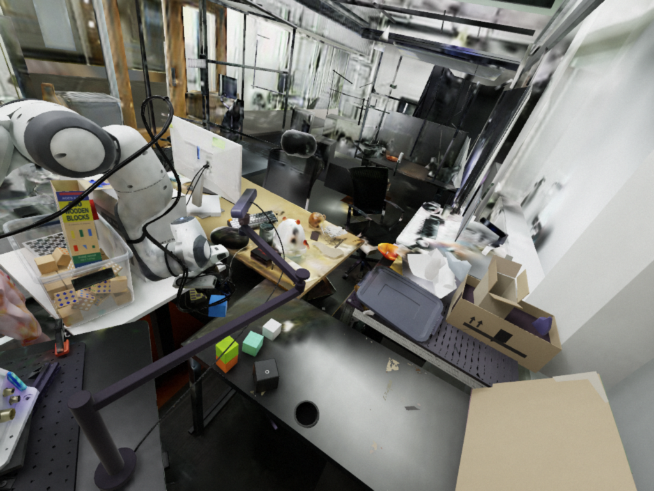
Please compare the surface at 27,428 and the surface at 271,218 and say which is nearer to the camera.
surface at 27,428
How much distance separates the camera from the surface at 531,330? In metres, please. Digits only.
1.21
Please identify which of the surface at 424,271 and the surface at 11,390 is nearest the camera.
surface at 11,390
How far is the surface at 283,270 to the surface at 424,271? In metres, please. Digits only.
0.89
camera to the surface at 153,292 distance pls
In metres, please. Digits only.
1.27
